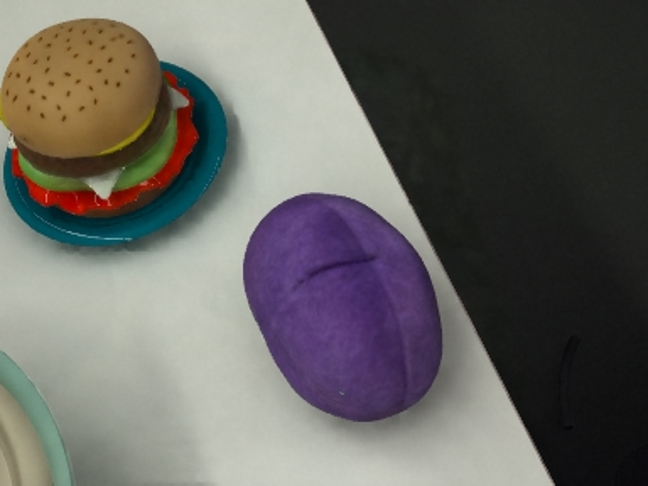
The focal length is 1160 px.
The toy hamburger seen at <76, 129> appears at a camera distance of 44.3 cm.
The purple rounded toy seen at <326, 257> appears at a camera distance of 39.9 cm.
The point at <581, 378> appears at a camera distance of 126.9 cm.
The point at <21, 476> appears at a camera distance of 35.5 cm.
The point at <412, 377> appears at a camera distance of 40.4 cm.
